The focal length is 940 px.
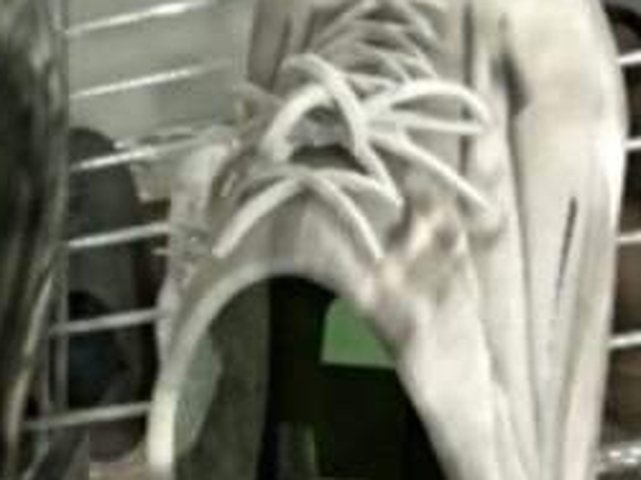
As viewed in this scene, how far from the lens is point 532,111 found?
9.45 inches

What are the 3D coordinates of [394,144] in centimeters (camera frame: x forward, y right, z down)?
(19.2, 1.5, -2.0)

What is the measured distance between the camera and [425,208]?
195 millimetres

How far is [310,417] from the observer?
0.25m

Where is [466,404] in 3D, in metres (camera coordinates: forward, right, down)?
(0.173, 0.026, 0.029)

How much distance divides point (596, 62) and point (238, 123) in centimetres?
10.7

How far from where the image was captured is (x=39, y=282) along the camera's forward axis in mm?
299

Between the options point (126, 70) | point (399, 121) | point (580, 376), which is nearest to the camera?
point (399, 121)

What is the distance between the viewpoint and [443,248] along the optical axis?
19.1 centimetres

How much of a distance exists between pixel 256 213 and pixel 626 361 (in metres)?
0.51

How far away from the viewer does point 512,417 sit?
0.609 feet

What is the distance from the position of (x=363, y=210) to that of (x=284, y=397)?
8.1 centimetres

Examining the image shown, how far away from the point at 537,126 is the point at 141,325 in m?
0.56

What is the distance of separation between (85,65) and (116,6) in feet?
0.28

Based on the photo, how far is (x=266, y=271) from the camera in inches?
7.03

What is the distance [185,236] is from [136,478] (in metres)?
0.28

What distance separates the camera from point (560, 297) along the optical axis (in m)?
0.23

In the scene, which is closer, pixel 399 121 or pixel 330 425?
pixel 399 121

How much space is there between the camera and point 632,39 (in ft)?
2.51

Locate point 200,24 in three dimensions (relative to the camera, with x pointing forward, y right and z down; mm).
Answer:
(738, -96, -173)

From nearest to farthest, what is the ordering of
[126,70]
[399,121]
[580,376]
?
[399,121] < [580,376] < [126,70]

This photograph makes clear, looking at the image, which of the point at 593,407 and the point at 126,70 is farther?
the point at 126,70
